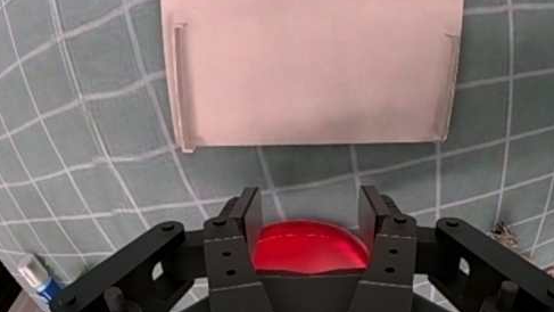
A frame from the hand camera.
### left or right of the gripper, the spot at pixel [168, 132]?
left

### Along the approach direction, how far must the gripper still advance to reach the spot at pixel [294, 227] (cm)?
2.5

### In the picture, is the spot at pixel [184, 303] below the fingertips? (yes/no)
yes

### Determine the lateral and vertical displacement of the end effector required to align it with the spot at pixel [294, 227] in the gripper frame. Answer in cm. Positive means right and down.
(-0.9, 2.3)

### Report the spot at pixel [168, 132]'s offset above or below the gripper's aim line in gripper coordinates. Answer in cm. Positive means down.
-3.5

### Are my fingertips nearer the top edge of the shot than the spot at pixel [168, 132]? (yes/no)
no

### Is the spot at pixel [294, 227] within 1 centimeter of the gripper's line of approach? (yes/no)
no

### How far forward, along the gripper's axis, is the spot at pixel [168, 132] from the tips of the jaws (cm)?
1.6

